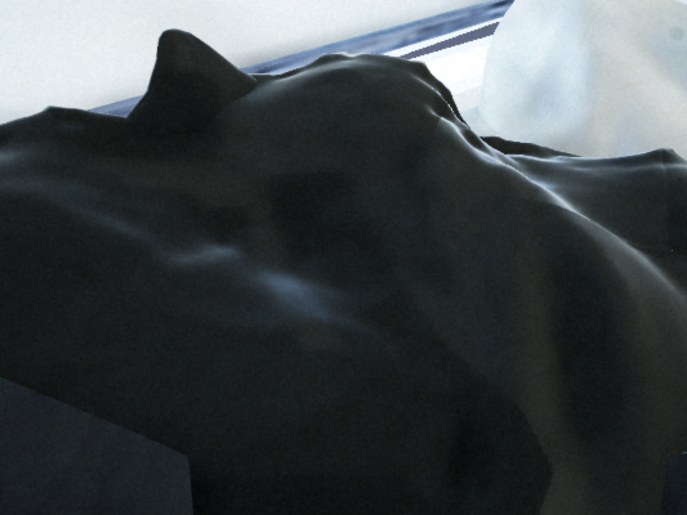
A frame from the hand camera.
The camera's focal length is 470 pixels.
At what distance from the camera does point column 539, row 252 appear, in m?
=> Roughly 0.123 m.
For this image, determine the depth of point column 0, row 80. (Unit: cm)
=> The camera is 20.1 cm from point column 0, row 80.
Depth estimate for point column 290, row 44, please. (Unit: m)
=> Point column 290, row 44 sits about 0.276 m away.
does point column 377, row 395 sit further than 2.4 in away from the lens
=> yes
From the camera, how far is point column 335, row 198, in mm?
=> It's about 155 mm away.
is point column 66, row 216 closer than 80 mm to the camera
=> no
